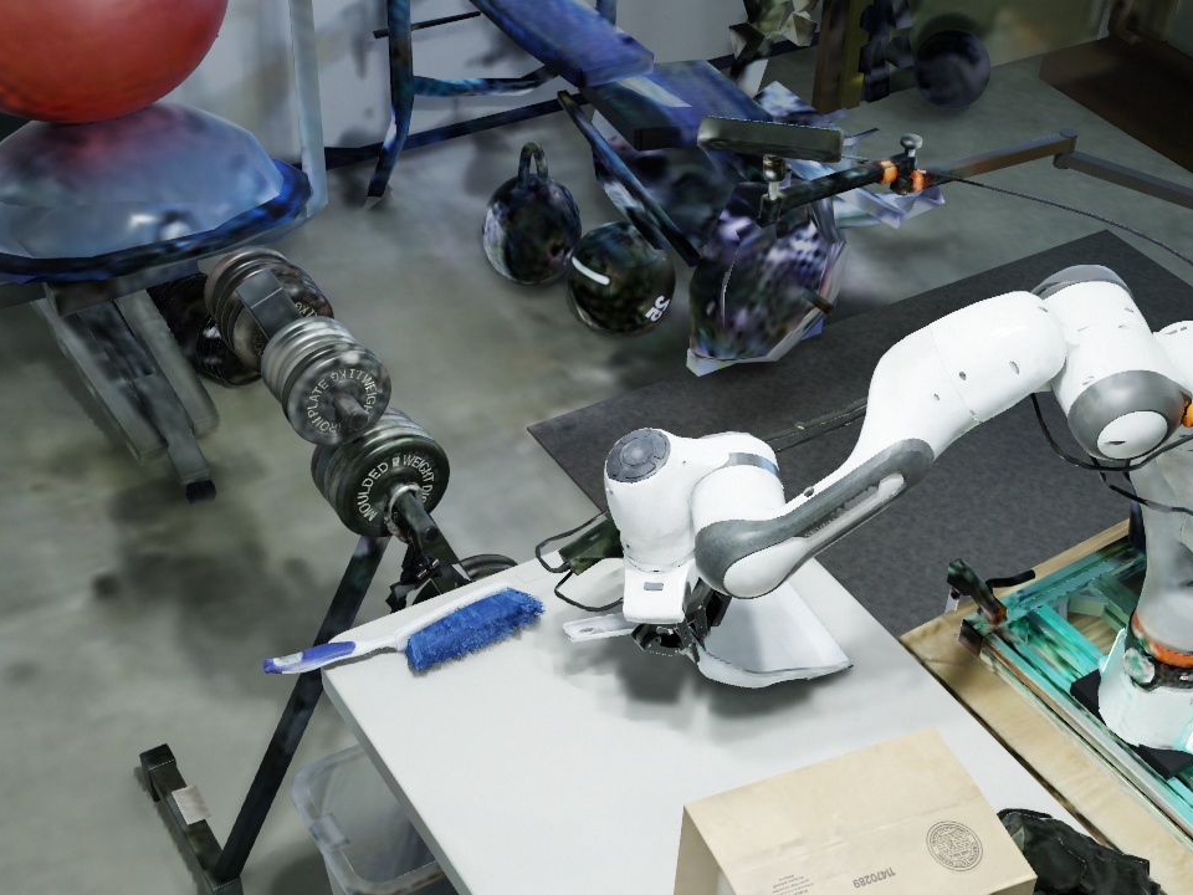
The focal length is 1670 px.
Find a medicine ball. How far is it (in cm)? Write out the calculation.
Position in the image: (636, 285)
Endpoints: (574, 247), (664, 314)
Span in the image = sqrt((664 - 574)^2 + (314 - 247)^2) = 112 px
True span ≈ 25.9 cm
Distance = focal length * true span / span in the image = 1670 * 25.9 / 112 = 386.2 cm
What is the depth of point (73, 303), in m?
3.099
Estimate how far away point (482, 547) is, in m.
3.363
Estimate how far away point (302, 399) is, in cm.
200.1
